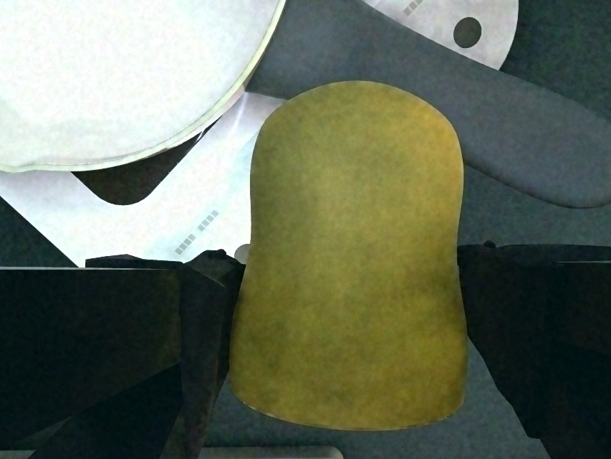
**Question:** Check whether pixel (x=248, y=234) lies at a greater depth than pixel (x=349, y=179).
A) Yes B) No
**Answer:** A) Yes

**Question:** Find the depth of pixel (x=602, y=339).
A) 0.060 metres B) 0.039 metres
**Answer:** A) 0.060 metres

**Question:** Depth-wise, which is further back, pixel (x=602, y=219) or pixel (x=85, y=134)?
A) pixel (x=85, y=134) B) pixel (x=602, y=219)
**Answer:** B) pixel (x=602, y=219)

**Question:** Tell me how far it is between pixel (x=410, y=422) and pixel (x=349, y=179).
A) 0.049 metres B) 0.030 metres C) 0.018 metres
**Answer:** B) 0.030 metres

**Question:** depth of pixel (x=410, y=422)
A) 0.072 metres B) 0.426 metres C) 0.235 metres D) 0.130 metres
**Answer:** A) 0.072 metres

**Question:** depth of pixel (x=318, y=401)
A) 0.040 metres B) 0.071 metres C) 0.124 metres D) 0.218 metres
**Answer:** B) 0.071 metres

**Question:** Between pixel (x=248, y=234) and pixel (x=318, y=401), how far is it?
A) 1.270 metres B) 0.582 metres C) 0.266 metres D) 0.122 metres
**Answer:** D) 0.122 metres

